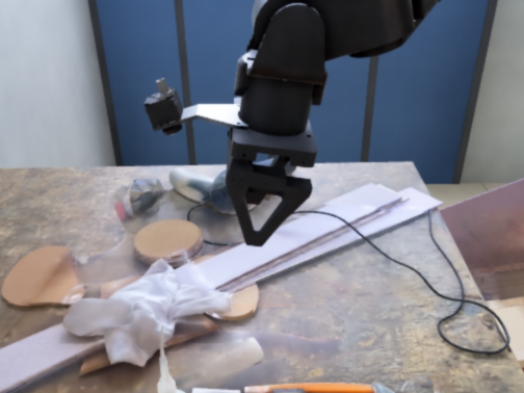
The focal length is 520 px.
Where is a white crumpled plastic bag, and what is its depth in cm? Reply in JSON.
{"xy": [157, 295], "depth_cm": 61.1}
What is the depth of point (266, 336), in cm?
57.4
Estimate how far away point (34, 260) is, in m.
0.724
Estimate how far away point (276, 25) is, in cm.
35.8
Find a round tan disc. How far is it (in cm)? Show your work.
Position in the image: (150, 245)
Edge pixels: (134, 239), (201, 239)
Apparent span = 201 − 134 = 67 px
Actual span ≈ 9.4 cm
Distance from the camera = focal length × actual span / apparent span = 520 × 9.4 / 67 = 73.0 cm
